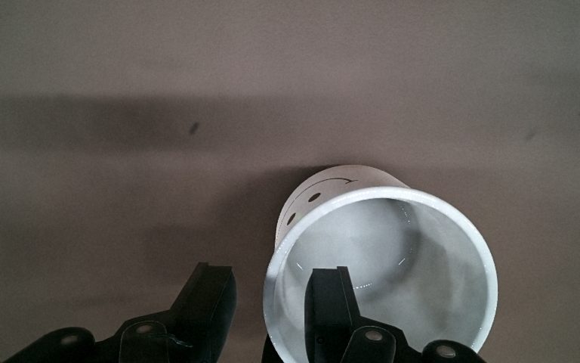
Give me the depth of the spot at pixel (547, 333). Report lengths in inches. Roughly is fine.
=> 10 in
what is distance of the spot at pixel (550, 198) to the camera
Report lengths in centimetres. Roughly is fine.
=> 25 cm
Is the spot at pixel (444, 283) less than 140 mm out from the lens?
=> No
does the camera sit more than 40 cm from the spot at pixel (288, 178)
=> No
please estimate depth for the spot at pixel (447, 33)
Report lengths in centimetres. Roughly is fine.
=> 23 cm
